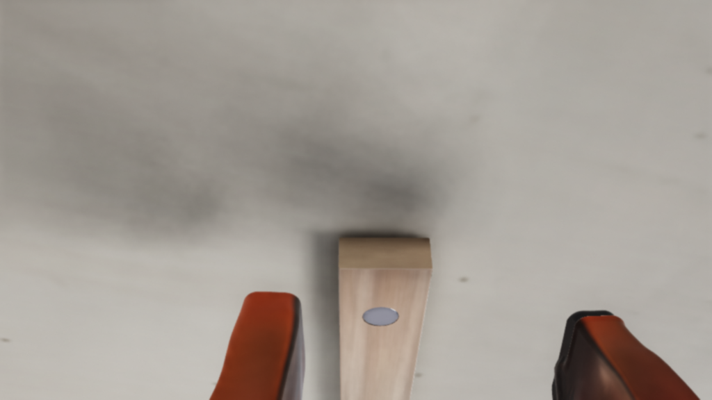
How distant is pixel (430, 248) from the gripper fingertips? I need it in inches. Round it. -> 1 inch
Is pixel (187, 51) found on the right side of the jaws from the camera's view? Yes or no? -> no
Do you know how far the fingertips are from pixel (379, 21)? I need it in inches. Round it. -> 2 inches
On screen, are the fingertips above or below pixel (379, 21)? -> below
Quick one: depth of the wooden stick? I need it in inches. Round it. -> 5 inches
